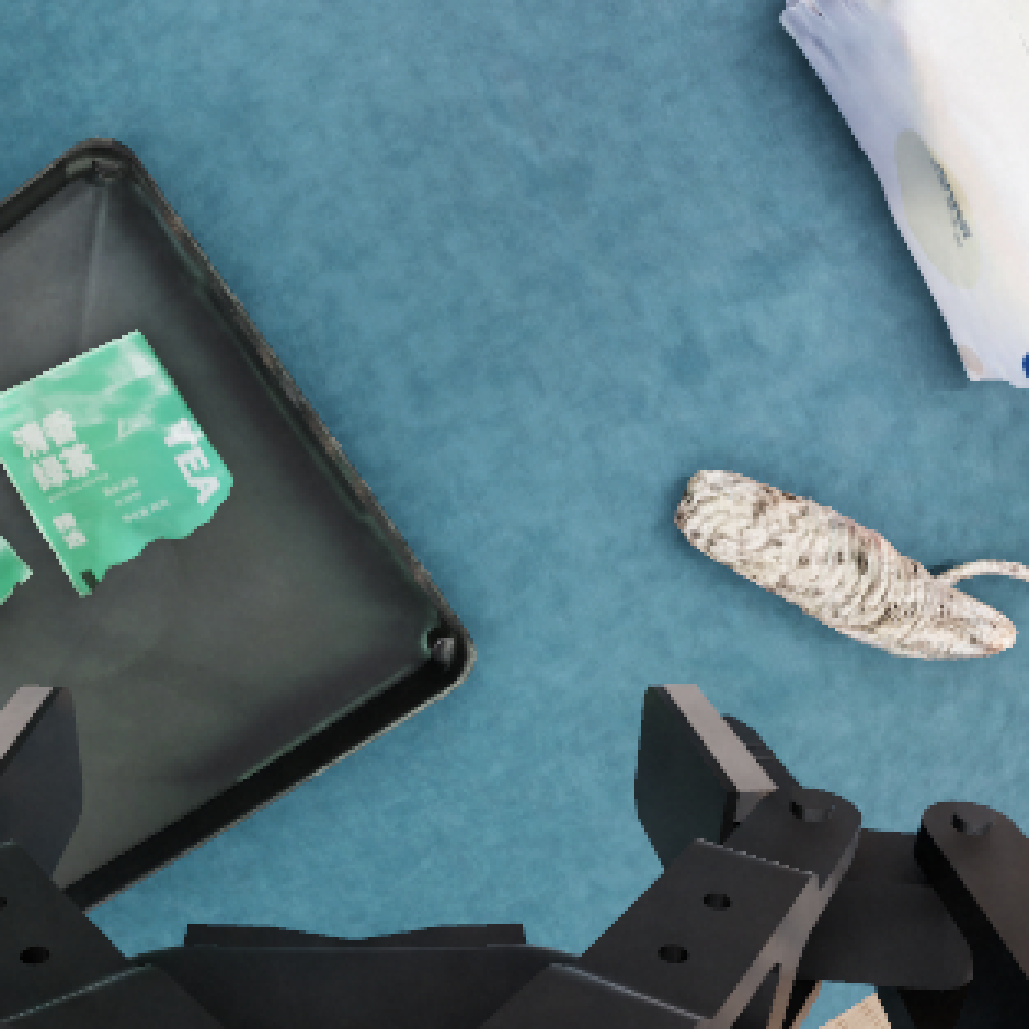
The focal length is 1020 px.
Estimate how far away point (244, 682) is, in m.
0.457
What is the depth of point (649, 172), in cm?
42.2
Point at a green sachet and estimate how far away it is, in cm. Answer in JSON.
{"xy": [116, 442], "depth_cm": 41.5}
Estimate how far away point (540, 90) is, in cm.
40.8
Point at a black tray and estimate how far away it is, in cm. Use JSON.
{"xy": [238, 646], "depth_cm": 45.3}
